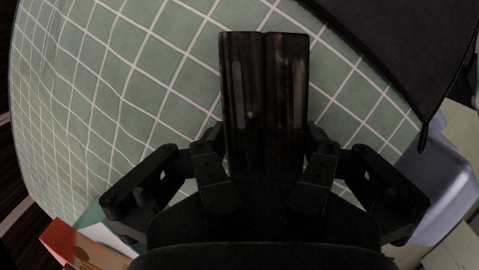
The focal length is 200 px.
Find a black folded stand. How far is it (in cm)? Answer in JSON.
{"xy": [260, 124], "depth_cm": 13.6}
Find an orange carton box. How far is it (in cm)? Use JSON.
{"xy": [101, 264], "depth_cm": 12.8}
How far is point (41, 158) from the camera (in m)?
0.227
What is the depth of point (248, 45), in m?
0.120
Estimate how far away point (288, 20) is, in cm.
16.3
